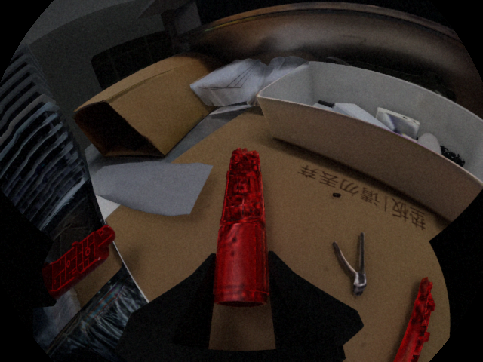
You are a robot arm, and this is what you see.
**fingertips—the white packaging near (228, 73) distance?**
It measures 41.7 cm.

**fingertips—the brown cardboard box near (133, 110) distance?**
It measures 32.4 cm.

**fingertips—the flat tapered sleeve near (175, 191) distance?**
It measures 10.9 cm.

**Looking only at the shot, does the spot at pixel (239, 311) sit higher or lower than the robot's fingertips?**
The spot at pixel (239, 311) is lower in the shot.

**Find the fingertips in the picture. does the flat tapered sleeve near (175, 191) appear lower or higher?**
In the picture, the flat tapered sleeve near (175, 191) appears higher than the fingertips.

